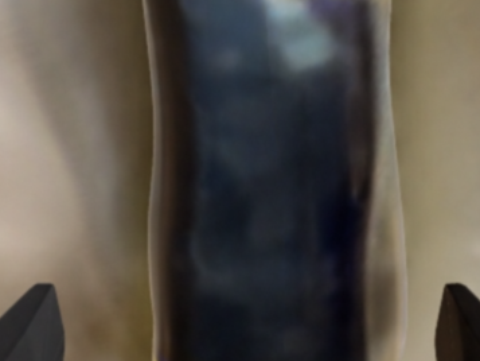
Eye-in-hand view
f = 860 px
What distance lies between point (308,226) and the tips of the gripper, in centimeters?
1.8 centimeters.
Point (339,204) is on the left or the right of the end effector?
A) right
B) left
A) right
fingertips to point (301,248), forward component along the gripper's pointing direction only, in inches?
0.2 inches.
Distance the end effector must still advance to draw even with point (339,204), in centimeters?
0.5 centimeters.
